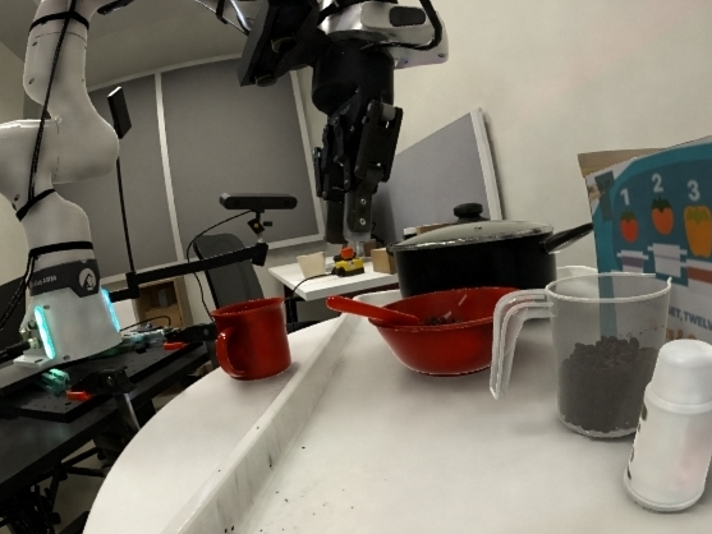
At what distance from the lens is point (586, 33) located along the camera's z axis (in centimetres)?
78.2

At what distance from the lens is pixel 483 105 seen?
133.0 centimetres

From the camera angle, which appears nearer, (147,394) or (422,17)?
(422,17)

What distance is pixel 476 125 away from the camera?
1309 mm

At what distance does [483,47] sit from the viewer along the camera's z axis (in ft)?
4.002

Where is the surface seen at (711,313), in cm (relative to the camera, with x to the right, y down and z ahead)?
(19.2, 1.9, 13.8)

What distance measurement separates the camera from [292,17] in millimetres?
230

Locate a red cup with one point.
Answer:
[252,348]

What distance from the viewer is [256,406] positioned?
0.323m

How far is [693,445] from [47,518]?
59.7 centimetres

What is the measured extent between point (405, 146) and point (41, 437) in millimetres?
2093

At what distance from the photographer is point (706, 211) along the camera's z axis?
0.135m

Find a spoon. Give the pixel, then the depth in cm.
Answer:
[347,303], 30.0 cm

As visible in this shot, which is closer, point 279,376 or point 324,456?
point 324,456

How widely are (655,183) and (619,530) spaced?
193 millimetres

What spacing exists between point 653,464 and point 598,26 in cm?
110.7

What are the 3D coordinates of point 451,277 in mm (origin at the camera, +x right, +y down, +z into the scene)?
(116, 12, 443)

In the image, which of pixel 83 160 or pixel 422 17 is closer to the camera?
pixel 422 17

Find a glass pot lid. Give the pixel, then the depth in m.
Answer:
[483, 228], 0.454 m

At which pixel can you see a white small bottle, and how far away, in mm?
(679, 380), 107 mm

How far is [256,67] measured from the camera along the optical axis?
0.292 meters

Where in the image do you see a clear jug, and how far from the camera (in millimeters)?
(615, 348), 162 millimeters
